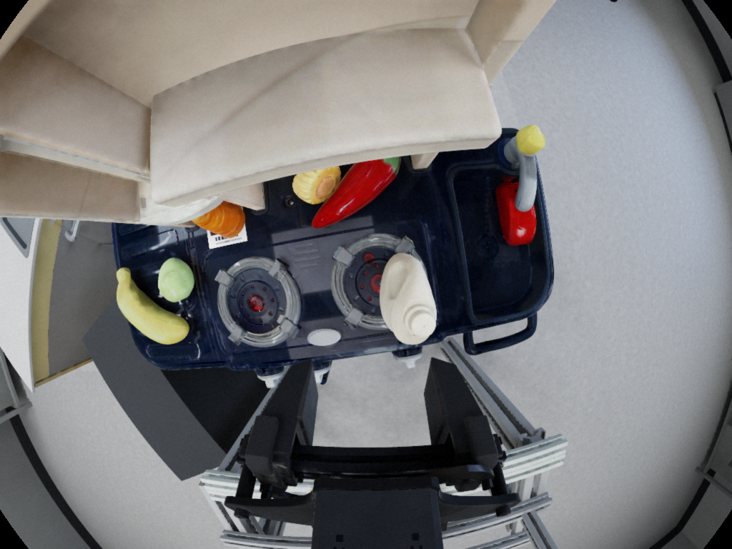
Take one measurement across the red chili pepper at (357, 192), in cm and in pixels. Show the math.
Physical size ≈ 2.8 cm
Endpoints: (343, 178), (368, 203)
Size in the image = √((368 - 343)² + (203 - 178)²) = 35 px
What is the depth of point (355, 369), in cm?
81.2
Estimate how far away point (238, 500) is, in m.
0.07
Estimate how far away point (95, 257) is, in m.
0.57
